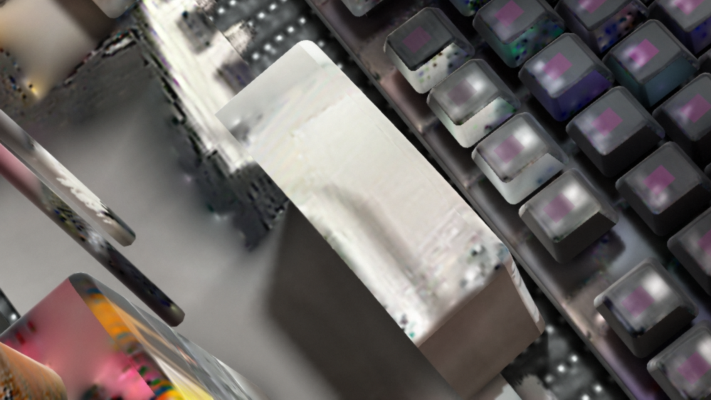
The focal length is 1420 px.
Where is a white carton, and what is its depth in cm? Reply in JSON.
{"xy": [471, 287], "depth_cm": 29.5}
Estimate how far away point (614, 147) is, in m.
0.335
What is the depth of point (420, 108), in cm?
36.6
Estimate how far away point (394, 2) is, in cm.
37.9
